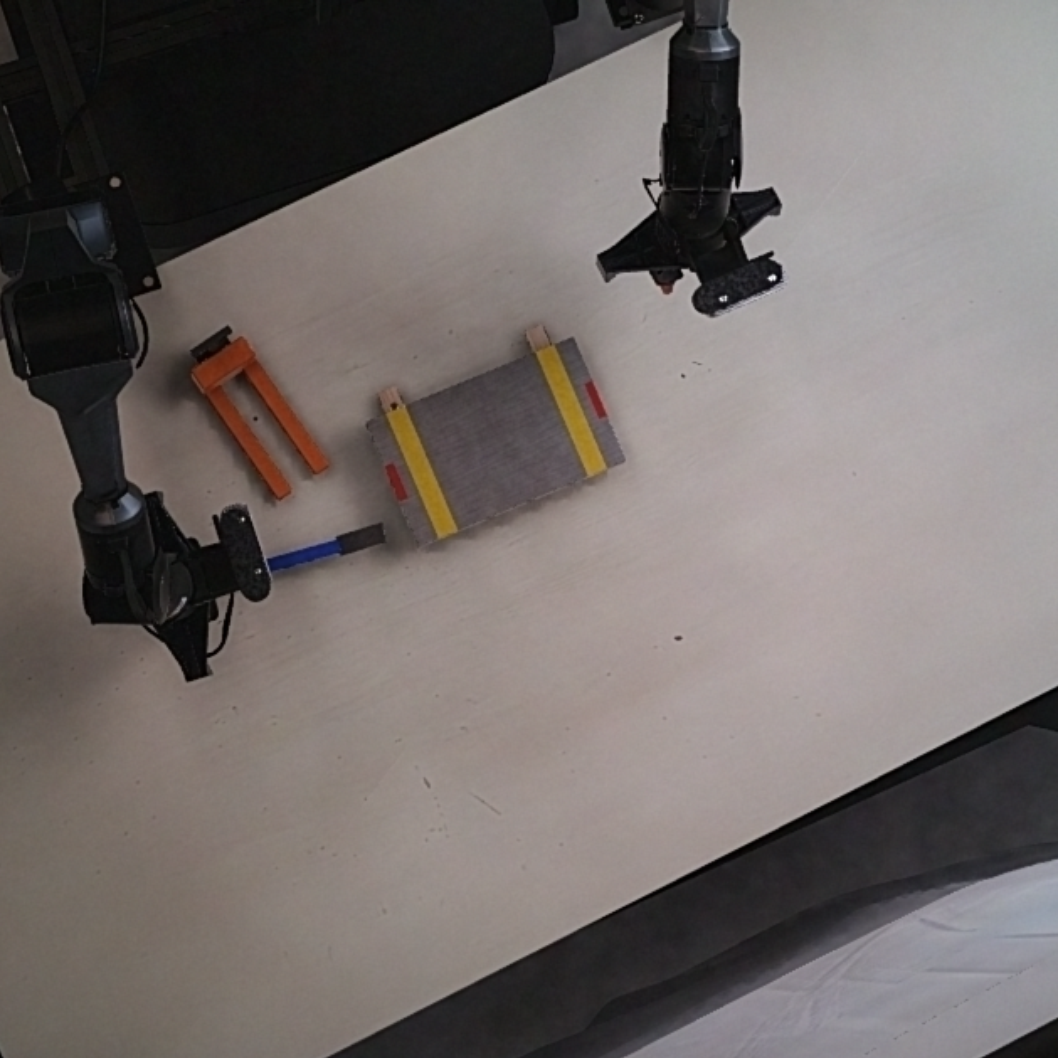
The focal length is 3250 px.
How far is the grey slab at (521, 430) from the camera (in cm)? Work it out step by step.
Real span ~ 20.1 cm
Endpoints: (392, 485), (600, 398)
Span in pixels = sqrt((600 - 392)**2 + (485 - 398)**2) = 225 px
Depth = focal length * real span / span in pixels = 3250 * 20.1 / 225 = 290.3 cm
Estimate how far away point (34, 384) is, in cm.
246.9
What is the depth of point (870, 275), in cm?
297.6
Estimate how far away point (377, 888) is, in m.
2.878
